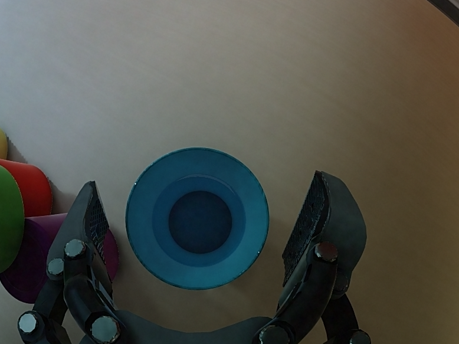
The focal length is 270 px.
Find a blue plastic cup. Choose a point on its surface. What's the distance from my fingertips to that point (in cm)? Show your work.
Where the fingertips would meet: pixel (201, 180), depth ≈ 13.4 cm
Blue plastic cup: pixel (205, 226), depth ≈ 16.9 cm
Ahead = object depth - fingertip depth = 16.9 - 13.4 = 3.5 cm
Right of the fingertips ≈ 0.2 cm
Down from the fingertips ≈ 3.3 cm
Distance = √(ahead² + right² + down²) = √(3.5² + 0.2² + 3.3²) = 4.8 cm
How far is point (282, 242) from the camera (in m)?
0.206
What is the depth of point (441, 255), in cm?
19.2
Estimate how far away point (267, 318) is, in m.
0.064
